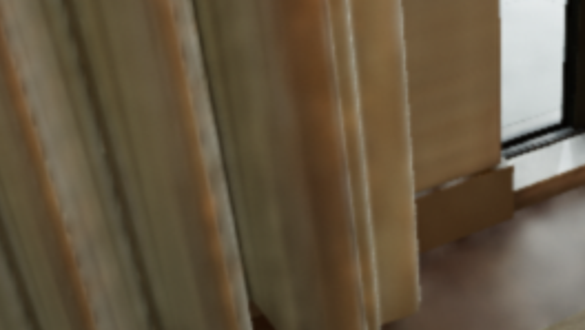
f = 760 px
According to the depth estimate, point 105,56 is 74 centimetres from the camera.
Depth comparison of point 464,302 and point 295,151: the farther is point 464,302.
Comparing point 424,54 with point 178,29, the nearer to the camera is point 178,29.
